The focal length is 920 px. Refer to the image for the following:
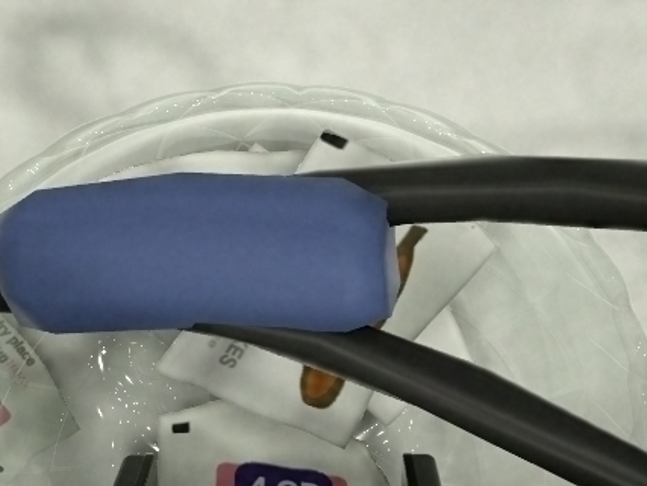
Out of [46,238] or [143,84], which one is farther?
[143,84]

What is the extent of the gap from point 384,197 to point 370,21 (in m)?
0.12

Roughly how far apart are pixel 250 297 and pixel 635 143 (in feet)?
0.47

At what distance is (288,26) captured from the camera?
7.06 inches

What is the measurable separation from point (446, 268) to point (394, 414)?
1.32 inches

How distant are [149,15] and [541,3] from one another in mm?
76

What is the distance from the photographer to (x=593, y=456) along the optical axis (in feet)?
0.21

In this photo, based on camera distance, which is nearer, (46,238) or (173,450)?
(46,238)

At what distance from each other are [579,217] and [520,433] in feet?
0.05

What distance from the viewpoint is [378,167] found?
0.07 meters

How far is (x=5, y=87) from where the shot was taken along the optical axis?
7.09 inches

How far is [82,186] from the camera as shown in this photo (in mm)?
70

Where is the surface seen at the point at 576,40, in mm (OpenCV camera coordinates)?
(50, -40, 183)

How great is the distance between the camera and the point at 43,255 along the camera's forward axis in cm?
6.7

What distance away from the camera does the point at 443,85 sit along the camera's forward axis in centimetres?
18.4

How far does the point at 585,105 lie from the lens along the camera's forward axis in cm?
18.7

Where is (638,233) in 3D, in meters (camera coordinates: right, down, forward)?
(0.067, -0.002, 0.197)

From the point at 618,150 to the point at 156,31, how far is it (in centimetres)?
9.6

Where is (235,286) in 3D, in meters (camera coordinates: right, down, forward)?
(-0.006, 0.003, 0.065)

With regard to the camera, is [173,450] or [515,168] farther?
[173,450]

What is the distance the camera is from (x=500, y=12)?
0.18 m
